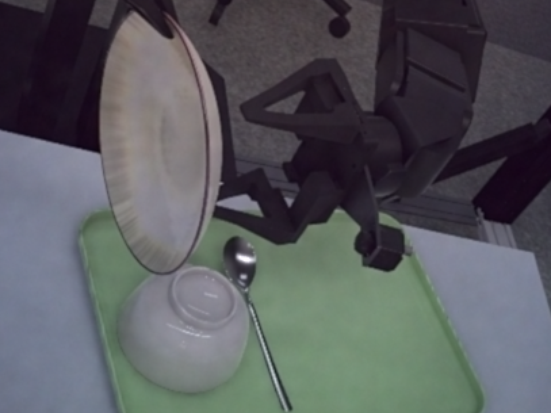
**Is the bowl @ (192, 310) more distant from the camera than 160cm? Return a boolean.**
false

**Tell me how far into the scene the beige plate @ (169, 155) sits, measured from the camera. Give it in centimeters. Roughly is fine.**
about 64cm

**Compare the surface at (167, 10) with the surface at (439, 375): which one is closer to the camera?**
the surface at (167, 10)

